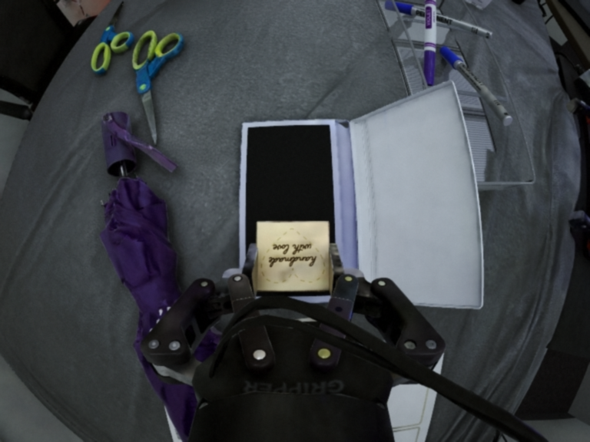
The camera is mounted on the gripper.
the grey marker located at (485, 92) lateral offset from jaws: Right 20.9 cm.
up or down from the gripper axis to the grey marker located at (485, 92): Up.
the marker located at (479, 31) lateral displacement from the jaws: Right 24.4 cm.
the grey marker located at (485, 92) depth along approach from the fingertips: 9.6 cm.
